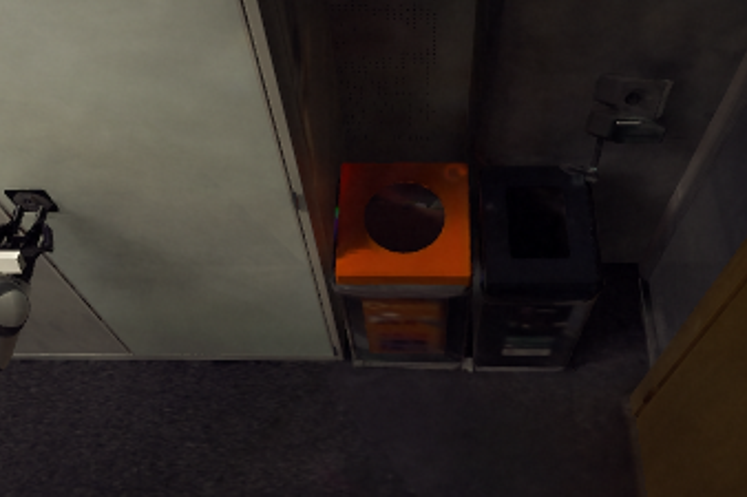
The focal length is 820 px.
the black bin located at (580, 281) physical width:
0.9 ft.
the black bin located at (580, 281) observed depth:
6.3 ft.
